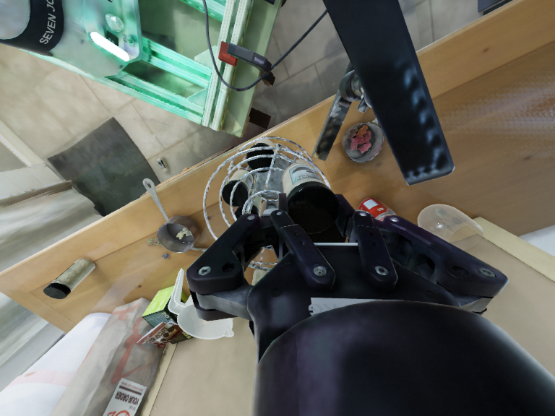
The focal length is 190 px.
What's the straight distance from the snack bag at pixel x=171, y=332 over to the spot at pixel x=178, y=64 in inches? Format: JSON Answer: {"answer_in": 24.6}
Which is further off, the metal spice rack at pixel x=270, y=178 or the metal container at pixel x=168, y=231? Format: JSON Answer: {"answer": "metal container"}
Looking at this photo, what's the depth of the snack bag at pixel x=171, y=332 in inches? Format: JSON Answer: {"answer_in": 18.7}
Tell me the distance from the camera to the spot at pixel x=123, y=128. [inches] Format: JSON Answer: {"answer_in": 46.4}
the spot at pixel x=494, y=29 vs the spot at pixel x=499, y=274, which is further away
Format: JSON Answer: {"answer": "spot at pixel x=494, y=29"}
